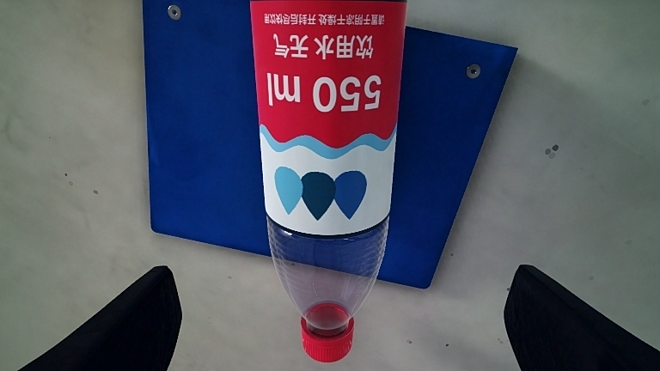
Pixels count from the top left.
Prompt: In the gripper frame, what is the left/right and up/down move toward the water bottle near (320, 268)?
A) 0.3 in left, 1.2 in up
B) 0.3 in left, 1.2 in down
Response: B)

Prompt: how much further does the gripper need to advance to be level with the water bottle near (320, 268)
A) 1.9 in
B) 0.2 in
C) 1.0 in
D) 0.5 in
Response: A)

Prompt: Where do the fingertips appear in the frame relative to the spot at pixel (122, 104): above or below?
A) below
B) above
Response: A)

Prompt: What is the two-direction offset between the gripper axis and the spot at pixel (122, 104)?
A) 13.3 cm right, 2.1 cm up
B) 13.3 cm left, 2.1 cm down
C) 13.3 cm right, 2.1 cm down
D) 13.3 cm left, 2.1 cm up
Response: D)

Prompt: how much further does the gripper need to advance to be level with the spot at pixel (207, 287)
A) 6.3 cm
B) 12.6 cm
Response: B)

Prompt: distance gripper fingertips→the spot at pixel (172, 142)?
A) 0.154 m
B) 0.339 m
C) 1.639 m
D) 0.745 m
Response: A)

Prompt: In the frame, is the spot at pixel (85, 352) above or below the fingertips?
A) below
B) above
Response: A)

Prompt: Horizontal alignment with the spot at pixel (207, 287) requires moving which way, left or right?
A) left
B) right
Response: A)

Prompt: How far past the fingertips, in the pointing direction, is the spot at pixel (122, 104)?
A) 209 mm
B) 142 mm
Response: B)

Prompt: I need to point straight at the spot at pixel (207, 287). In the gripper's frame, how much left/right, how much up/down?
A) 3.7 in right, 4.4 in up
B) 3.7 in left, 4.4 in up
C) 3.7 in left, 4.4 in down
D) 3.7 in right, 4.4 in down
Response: C)

